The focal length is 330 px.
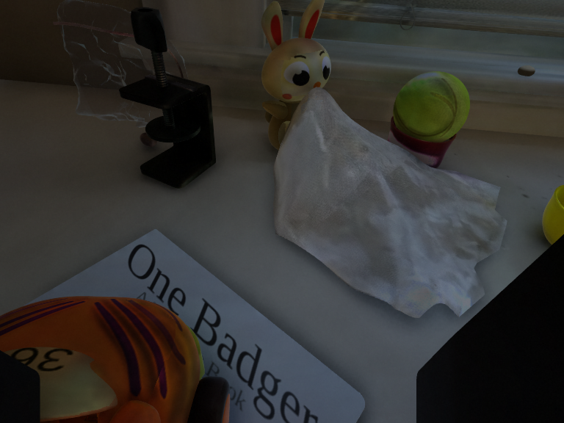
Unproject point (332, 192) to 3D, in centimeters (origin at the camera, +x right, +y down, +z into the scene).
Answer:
(3.7, -1.4, 24.3)

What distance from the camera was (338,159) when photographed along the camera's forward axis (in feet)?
0.818

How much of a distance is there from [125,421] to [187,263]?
120mm

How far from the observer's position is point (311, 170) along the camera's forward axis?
250 millimetres

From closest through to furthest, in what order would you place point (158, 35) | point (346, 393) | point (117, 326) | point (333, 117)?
1. point (117, 326)
2. point (346, 393)
3. point (158, 35)
4. point (333, 117)

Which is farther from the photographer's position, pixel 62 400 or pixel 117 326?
pixel 117 326

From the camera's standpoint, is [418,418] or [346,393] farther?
[346,393]

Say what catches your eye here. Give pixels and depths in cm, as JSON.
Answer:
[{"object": "black clamp", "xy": [175, 95], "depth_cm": 23.9}, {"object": "white crumpled sheet", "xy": [409, 244], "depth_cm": 21.6}, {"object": "tennis ball", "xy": [424, 100], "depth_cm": 26.8}]

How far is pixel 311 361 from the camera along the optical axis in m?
0.158

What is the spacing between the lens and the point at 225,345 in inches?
6.38

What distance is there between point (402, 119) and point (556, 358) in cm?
27.9

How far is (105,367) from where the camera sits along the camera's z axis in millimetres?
94

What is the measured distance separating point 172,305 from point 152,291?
0.051 feet

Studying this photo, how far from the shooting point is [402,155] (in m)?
0.279

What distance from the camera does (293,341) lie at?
6.51 inches

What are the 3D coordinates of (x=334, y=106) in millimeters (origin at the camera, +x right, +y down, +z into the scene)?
(42, -84, 266)

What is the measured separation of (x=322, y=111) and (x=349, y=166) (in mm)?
50

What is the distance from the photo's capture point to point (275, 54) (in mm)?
267
